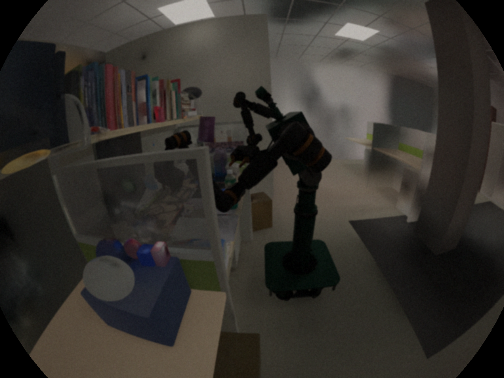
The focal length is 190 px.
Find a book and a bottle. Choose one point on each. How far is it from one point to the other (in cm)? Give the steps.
Book: at (101, 110), depth ≈ 47.7 cm
Bottle: at (220, 167), depth ≈ 151.3 cm
Gap across the image ≈ 28.4 cm
Depth gap = 151.3 - 47.7 = 103.6 cm
Distance = √(gap across the image² + depth gap²) = √(28.4² + 103.6²) = 107.4 cm
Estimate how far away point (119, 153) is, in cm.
58.8
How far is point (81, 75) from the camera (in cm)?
34.7
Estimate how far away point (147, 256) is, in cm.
41.6
